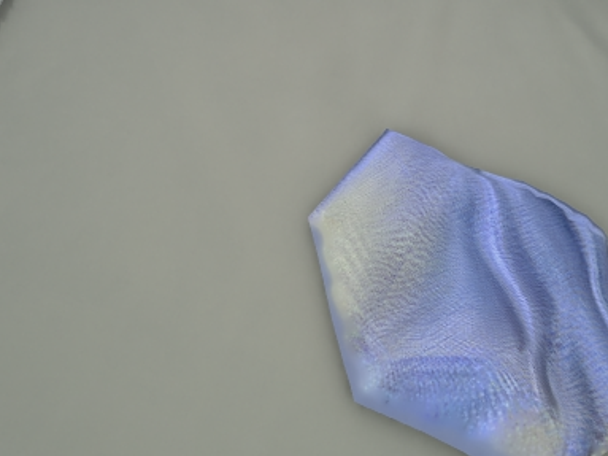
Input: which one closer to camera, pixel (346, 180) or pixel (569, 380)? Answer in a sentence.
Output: Pixel (569, 380) is closer to the camera.
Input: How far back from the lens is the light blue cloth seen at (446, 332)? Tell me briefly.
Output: Looks like 22 centimeters.
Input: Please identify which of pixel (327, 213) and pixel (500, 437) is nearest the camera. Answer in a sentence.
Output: Pixel (500, 437) sits closer.
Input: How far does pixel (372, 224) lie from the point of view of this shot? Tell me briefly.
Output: Looks like 24 centimeters.
